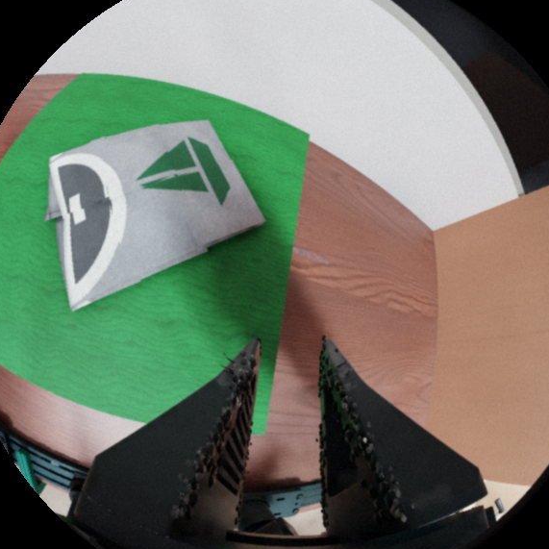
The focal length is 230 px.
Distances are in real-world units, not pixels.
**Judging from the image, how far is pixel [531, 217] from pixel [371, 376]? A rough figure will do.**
Close to 0.65m.

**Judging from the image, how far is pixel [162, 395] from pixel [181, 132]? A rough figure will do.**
Close to 0.28m.

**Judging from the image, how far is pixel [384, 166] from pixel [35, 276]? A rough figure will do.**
Close to 0.70m.

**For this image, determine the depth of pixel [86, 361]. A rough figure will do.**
It's roughly 0.14m from the lens.

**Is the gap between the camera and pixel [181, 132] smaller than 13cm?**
No.

